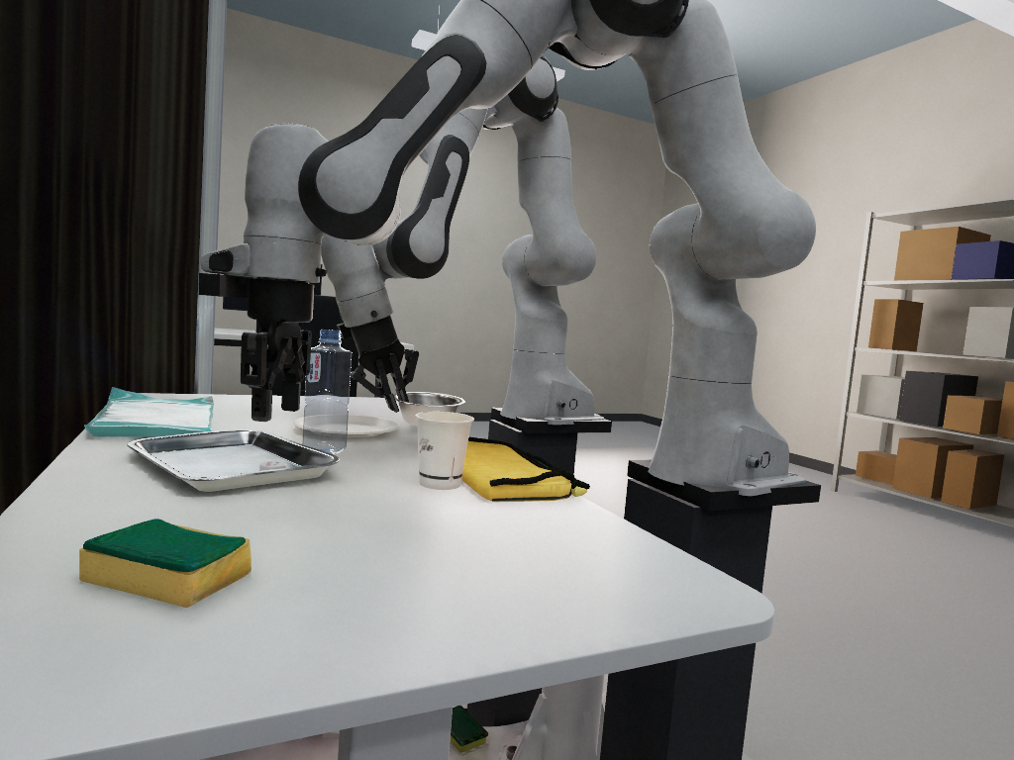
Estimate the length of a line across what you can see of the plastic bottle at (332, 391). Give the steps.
Real span ~ 6.2 cm
Edges: (305, 390), (349, 393)
Apparent span = sqrt((349 - 305)**2 + (393 - 390)**2) = 44 px
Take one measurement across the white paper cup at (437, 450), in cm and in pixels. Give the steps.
Real span ~ 6.0 cm
Edges: (417, 450), (466, 450)
Apparent span = 466 - 417 = 49 px
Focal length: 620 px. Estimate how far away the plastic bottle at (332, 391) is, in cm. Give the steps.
Depth = focal length * real span / apparent span = 620 * 6.2 / 44 = 87.4 cm
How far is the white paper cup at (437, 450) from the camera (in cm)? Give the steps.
Depth = focal length * real span / apparent span = 620 * 6.0 / 49 = 75.9 cm
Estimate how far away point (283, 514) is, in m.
0.634
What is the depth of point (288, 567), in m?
0.506
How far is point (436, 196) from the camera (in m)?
1.023
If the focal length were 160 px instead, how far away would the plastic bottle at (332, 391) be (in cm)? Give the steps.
Depth = focal length * real span / apparent span = 160 * 6.2 / 44 = 22.5 cm
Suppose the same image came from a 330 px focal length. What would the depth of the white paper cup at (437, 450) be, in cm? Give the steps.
Depth = focal length * real span / apparent span = 330 * 6.0 / 49 = 40.4 cm
